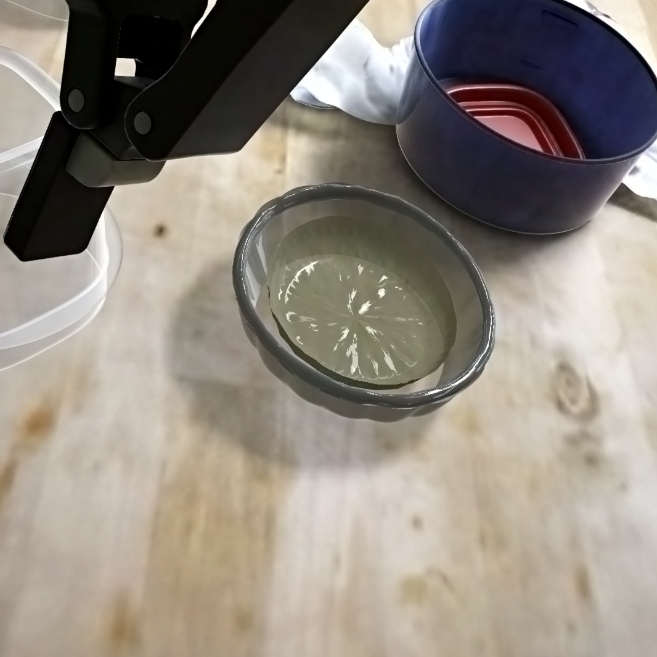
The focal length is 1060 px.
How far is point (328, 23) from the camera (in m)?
0.208
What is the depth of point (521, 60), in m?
0.488
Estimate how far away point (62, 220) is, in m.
0.246
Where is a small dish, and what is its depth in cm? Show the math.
Pixel: (401, 269)
Edges: (255, 214), (464, 389)
Span in the image = sqrt((464 - 255)**2 + (389 - 214)**2) = 273 px
Actual span ~ 9.4 cm
Distance from the camera = focal length * actual span / span in the image = 1060 * 9.4 / 273 = 36.5 cm
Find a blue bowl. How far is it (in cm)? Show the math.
Pixel: (523, 24)
Edges: (416, 24), (618, 186)
Span in the image = sqrt((618 - 416)**2 + (186 - 24)**2) = 259 px
Actual span ~ 10.6 cm
Distance from the camera = focal length * actual span / span in the image = 1060 * 10.6 / 259 = 43.4 cm
